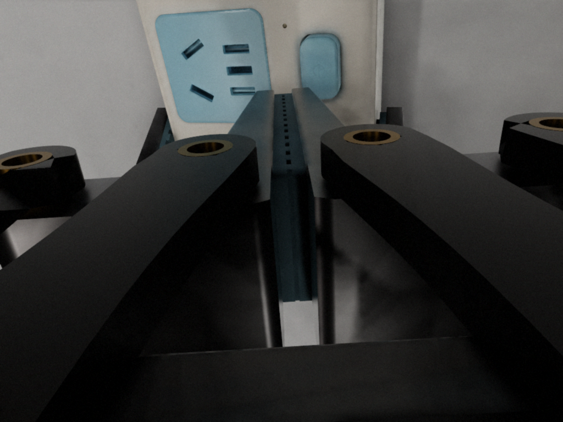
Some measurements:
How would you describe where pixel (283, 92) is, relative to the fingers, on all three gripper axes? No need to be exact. 0 centimeters to the left / 1 centimeter up / 2 centimeters forward.
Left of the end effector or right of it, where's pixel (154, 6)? Left.
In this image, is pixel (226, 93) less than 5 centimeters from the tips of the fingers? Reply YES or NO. YES.
